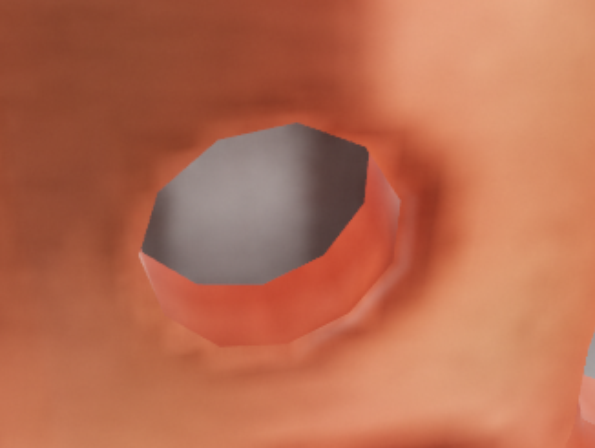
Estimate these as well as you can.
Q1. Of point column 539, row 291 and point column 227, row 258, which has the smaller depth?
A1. Point column 539, row 291

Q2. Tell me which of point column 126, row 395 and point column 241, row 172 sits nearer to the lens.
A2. Point column 126, row 395

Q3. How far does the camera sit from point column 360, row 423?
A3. 63 mm

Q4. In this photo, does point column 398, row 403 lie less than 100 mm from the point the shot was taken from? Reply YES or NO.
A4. YES

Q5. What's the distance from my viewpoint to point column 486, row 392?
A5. 65 mm

